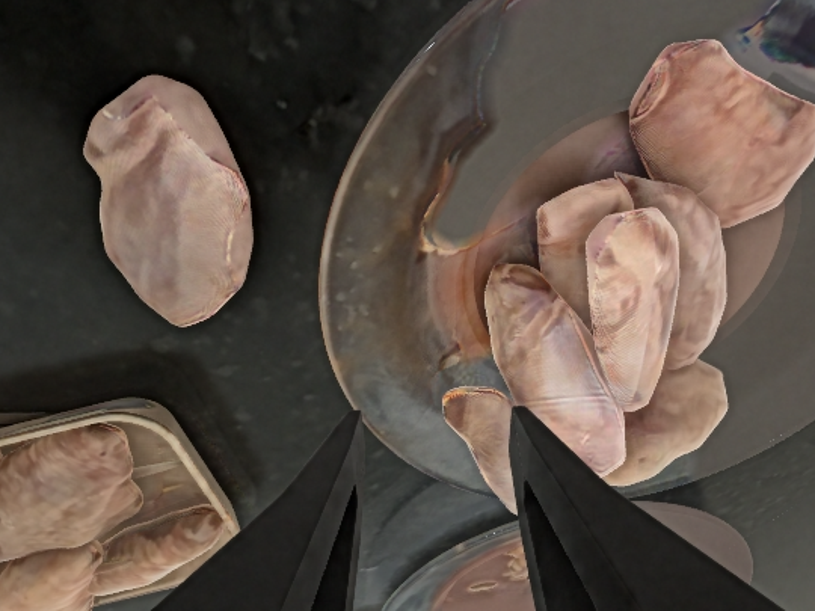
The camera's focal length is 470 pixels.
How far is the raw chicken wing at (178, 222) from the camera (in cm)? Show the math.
Actual size ≈ 7.3 cm
Edges: (121, 93), (217, 311)
Apparent size = √((217 - 121)² + (311 - 93)²) = 238 px
Distance from the camera = focal length · actual size / apparent size = 470 · 7.3 / 238 = 14.4 cm
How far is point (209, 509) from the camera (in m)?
0.215
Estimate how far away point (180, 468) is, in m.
0.219
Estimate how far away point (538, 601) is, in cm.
8.6
